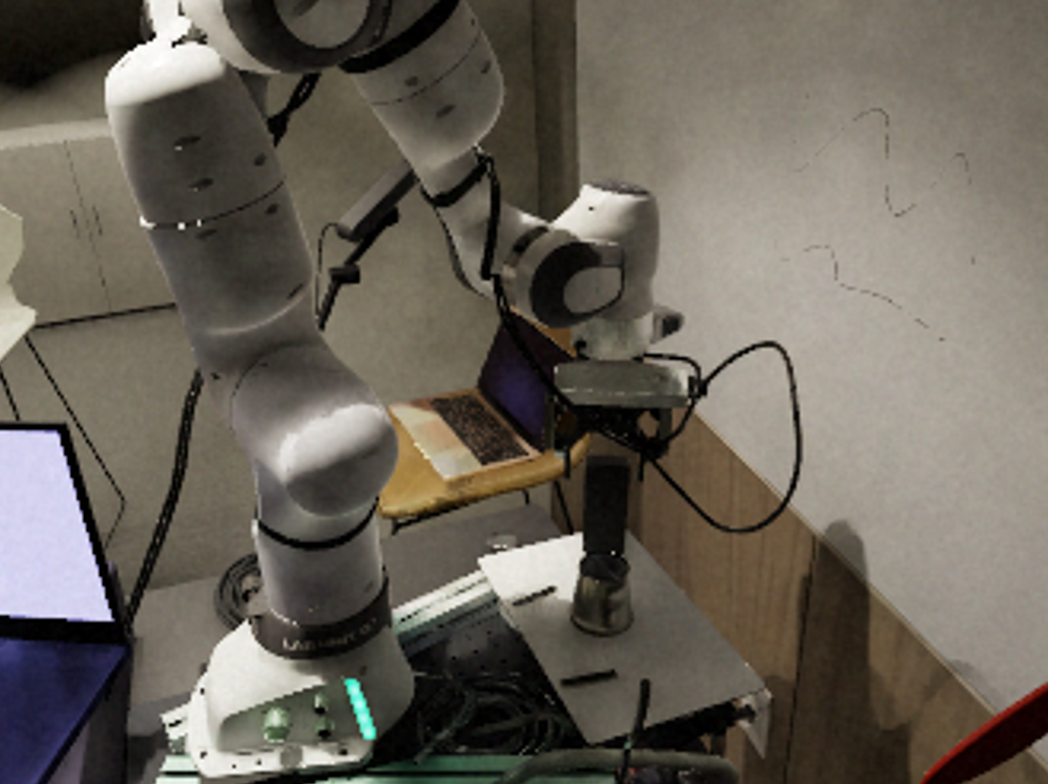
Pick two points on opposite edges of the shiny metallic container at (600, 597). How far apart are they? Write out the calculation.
Actual size ≈ 8.9 cm
Opposite edges: (600, 552), (600, 636)
Apparent size = 636 - 552 = 84 px
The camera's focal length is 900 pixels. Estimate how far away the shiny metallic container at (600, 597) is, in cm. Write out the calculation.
Depth = focal length × actual size / apparent size = 900 × 8.9 / 84 = 95.4 cm
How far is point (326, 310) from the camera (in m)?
1.228
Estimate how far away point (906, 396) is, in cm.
103.3
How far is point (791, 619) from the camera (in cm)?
139.0
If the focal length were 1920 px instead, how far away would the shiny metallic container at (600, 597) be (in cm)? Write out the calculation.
Depth = focal length × actual size / apparent size = 1920 × 8.9 / 84 = 203.4 cm
